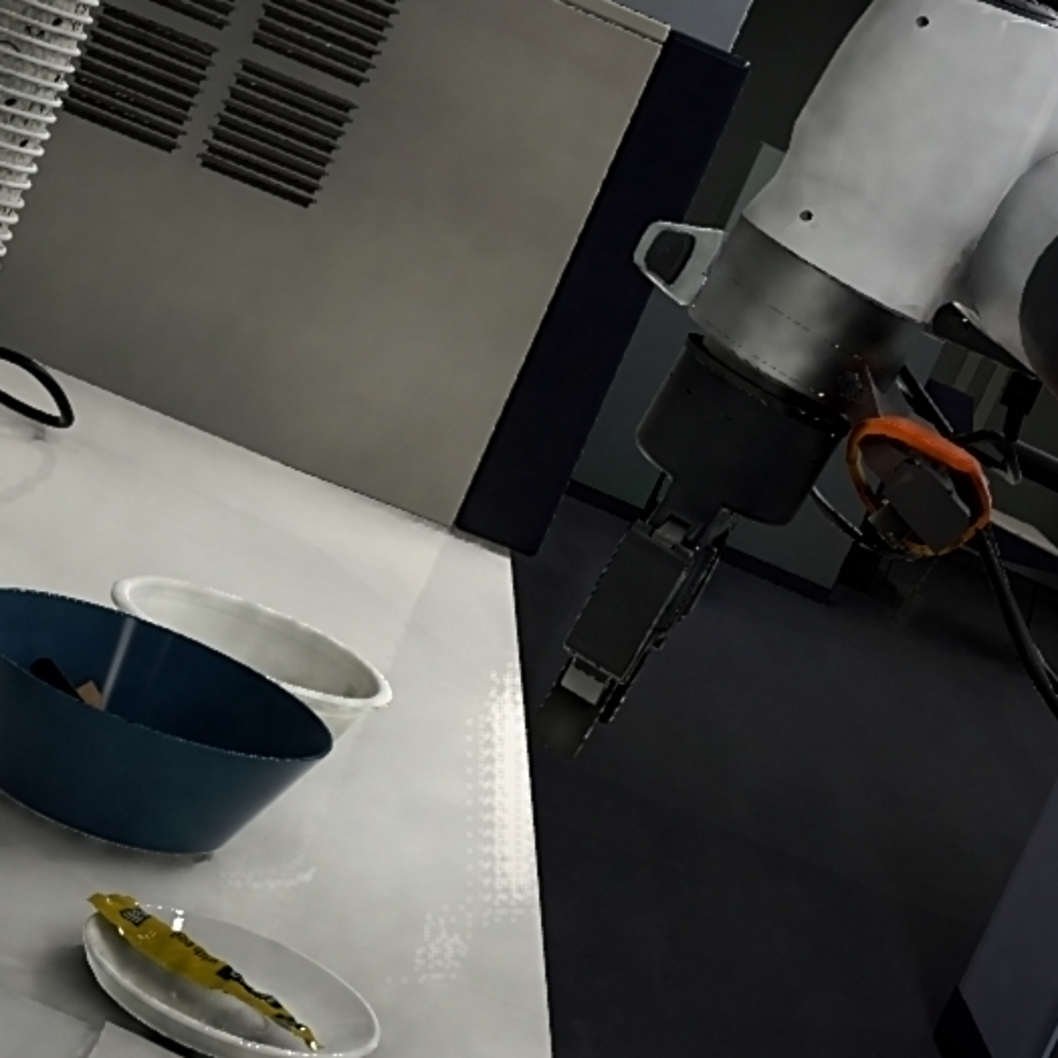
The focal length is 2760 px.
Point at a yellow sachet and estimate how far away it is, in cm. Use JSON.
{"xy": [130, 917], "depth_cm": 106.8}
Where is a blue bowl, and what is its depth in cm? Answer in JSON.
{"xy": [194, 782], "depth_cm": 118.6}
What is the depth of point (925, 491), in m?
1.072
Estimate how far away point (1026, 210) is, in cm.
110.2
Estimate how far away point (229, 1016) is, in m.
1.068
